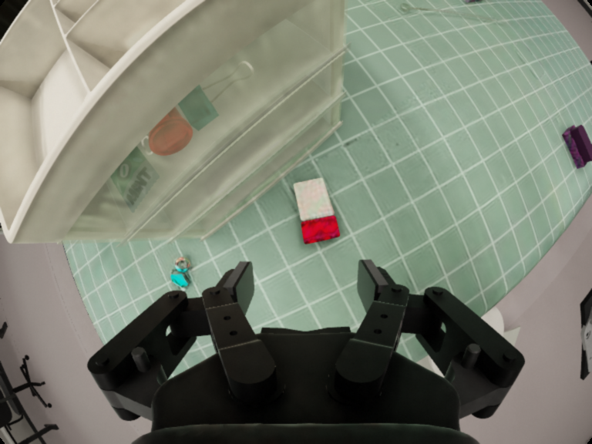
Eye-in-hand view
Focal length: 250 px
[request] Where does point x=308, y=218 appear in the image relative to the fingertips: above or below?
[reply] Above.
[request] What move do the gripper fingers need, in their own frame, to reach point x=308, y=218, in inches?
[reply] Right by 0.1 in; up by 0.4 in; forward by 4.6 in.
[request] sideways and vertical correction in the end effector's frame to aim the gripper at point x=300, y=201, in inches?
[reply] Left by 0.2 in; up by 1.1 in.
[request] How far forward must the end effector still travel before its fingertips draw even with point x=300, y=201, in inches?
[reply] Approx. 4.8 in.
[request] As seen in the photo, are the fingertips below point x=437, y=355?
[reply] No.
